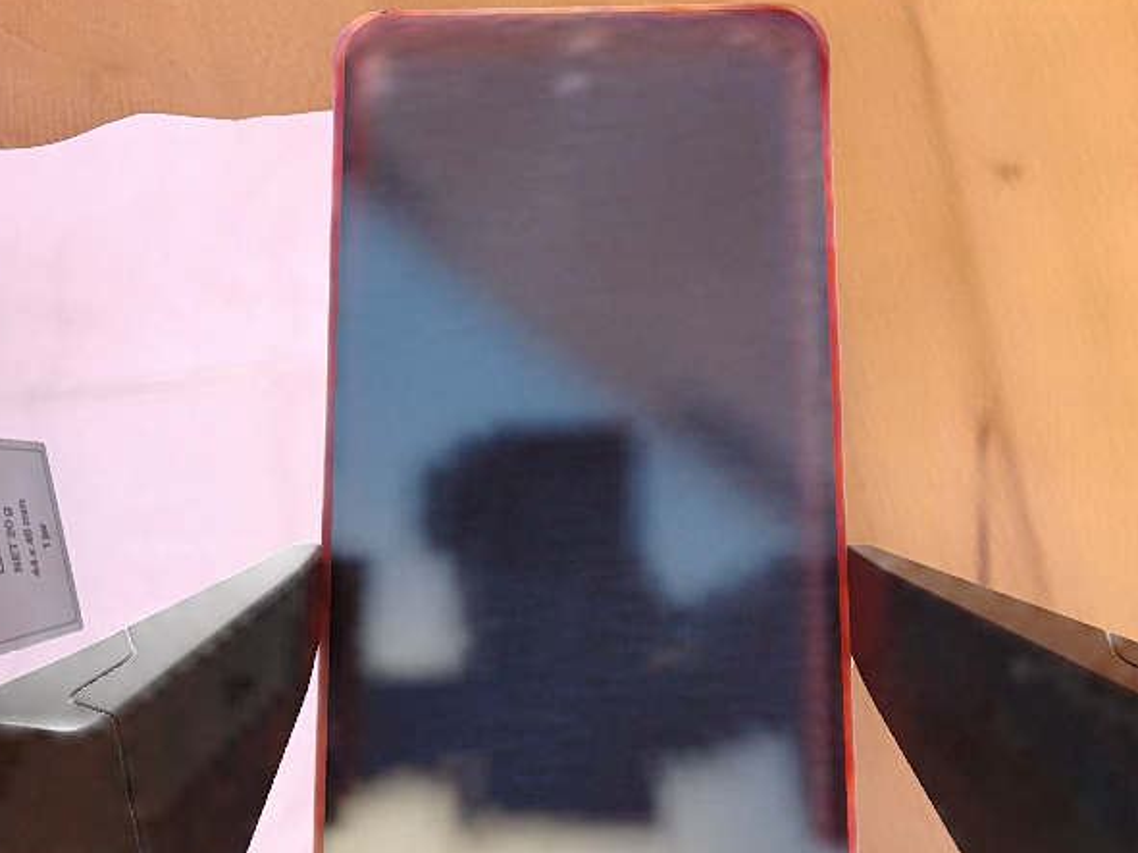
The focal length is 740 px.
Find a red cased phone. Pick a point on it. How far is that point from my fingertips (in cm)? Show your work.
Where the fingertips would meet: pixel (567, 578), depth ≈ 11.2 cm
Red cased phone: pixel (526, 309), depth ≈ 11.0 cm
Forward = object depth - fingertip depth = 11.0 - 11.2 = -0.2 cm
Right of the fingertips ≈ -0.6 cm
Down from the fingertips ≈ -4.0 cm
Total distance = √(forward² + right² + down²) = √((-0.2)² + (-0.6)² + (-4.0)²) = 4.0 cm
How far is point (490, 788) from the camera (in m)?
0.10
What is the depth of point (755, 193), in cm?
11.0
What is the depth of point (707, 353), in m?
0.11
